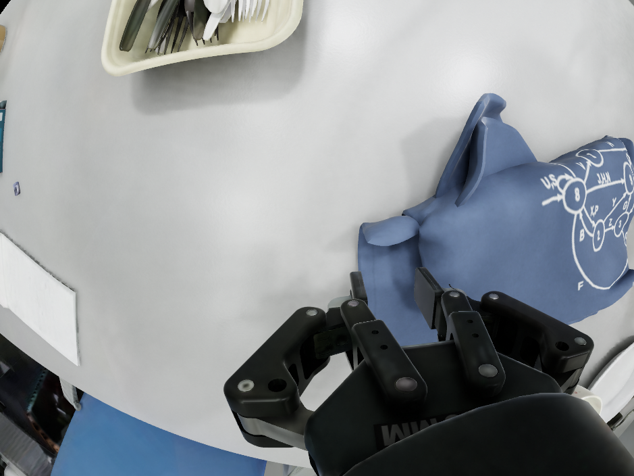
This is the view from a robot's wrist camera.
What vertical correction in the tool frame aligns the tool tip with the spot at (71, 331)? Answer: Down: 9.6 cm
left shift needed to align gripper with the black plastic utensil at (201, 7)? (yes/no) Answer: Yes
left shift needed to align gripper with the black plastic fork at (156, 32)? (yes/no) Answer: Yes
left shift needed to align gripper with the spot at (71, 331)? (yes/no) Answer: Yes
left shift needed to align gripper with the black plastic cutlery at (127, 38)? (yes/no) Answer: Yes
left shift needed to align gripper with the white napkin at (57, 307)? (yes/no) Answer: Yes
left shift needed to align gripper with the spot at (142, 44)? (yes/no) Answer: Yes
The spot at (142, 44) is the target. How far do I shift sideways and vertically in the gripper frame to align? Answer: Left: 18.5 cm, up: 18.4 cm
